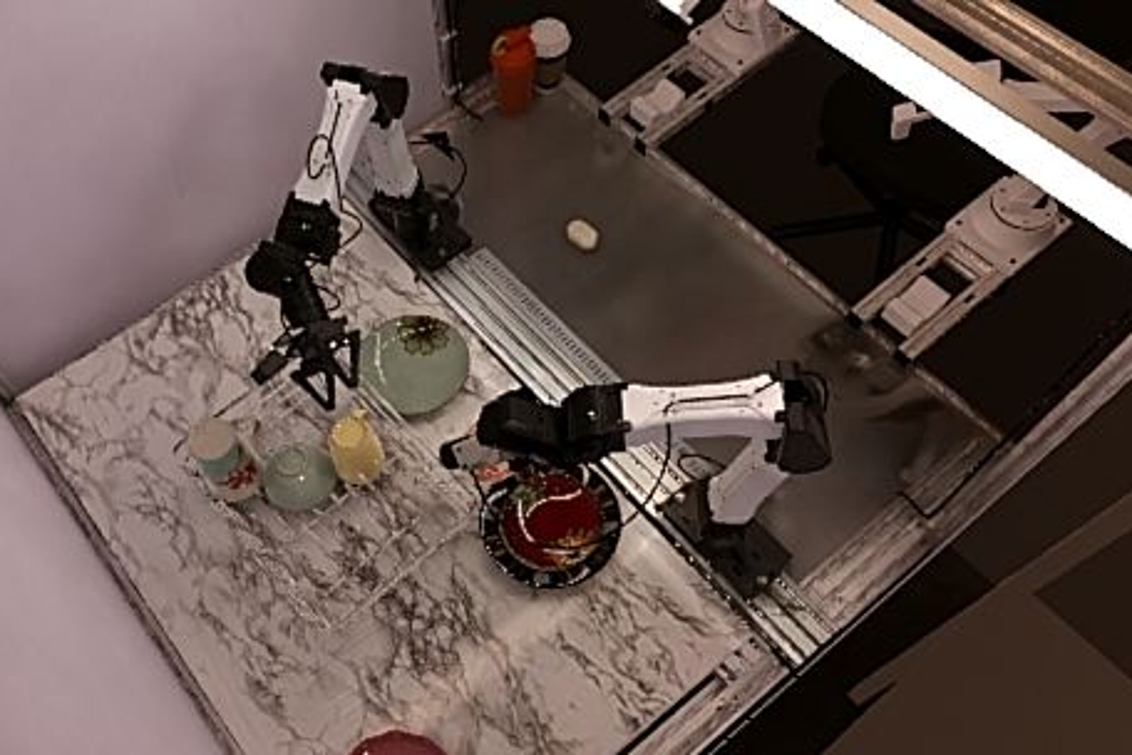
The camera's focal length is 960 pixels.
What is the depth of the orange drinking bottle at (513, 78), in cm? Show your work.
True size ≈ 16.7 cm
Edge pixels: (513, 29), (513, 113)
Size in pixels = 113 - 29 = 84 px
Depth = focal length * true size / size in pixels = 960 * 16.7 / 84 = 190.9 cm
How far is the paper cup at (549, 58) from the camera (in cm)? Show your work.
True size ≈ 13.7 cm
Edge pixels: (549, 19), (549, 93)
Size in pixels = 93 - 19 = 74 px
Depth = focal length * true size / size in pixels = 960 * 13.7 / 74 = 177.7 cm
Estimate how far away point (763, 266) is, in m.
1.74
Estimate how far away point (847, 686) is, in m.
2.14
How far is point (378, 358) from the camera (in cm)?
168.9
